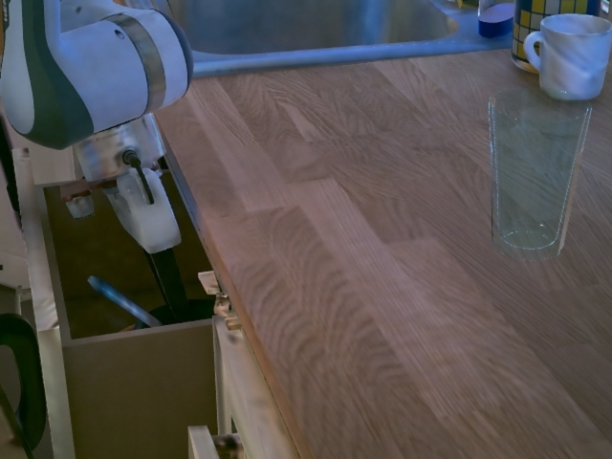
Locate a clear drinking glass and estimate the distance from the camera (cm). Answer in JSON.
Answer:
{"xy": [549, 136], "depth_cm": 91.9}

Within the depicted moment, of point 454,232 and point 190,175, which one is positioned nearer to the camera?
point 454,232

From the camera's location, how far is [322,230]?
1.036 m

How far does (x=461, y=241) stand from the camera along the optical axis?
3.335 feet

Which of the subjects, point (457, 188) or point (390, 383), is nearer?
point (390, 383)

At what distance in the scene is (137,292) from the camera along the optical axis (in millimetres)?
1364

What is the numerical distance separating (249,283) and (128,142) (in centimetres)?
25.2

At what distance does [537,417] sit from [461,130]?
52.3cm

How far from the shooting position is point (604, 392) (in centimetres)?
81.0

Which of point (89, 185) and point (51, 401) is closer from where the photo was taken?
point (51, 401)

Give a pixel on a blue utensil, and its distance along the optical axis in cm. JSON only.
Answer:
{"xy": [98, 286], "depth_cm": 118.9}

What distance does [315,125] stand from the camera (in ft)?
4.147

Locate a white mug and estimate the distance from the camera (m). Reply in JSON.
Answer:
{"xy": [581, 52], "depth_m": 1.286}

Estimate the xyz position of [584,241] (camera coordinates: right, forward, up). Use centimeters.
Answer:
(24.9, 101.5, -1.1)

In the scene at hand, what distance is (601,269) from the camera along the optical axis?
3.183ft

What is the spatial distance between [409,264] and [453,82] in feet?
1.530

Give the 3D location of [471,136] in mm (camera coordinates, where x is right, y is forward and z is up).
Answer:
(180, 1235, 101)

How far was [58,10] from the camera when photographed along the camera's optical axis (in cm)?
97.6

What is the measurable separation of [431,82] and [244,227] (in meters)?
0.439

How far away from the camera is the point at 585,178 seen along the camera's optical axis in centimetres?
113.6
